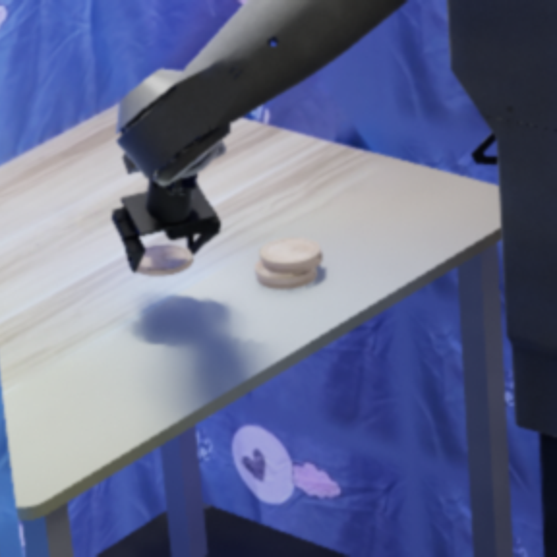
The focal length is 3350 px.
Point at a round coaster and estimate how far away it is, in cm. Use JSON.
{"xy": [294, 256], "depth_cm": 431.5}
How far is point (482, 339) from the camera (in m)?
4.566
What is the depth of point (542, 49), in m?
3.829
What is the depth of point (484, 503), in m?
4.686
